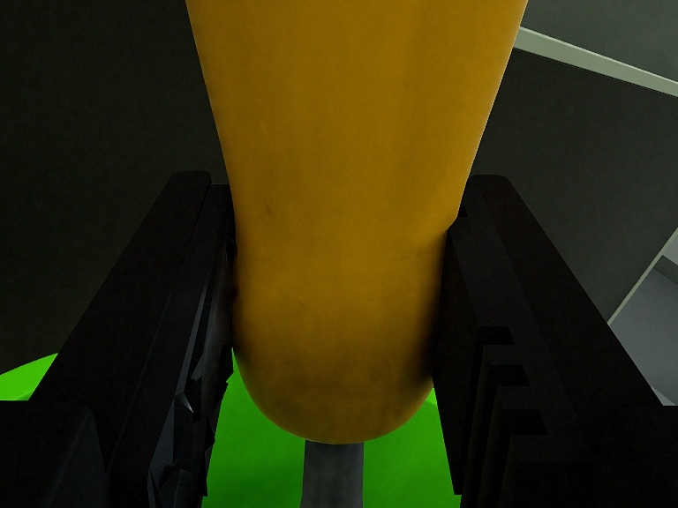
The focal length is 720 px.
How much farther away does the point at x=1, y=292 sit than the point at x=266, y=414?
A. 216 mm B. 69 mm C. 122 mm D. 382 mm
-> D
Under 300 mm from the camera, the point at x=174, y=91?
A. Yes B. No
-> B
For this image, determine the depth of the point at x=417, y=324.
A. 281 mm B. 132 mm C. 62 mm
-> C
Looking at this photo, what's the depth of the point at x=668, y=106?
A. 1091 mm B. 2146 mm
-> A
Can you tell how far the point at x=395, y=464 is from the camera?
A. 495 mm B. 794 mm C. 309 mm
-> C
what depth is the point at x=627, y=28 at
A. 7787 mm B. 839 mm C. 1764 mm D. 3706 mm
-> B
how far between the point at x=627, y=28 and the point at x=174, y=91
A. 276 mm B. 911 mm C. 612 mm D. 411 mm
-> C
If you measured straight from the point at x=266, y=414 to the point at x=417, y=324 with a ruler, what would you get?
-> 19 mm
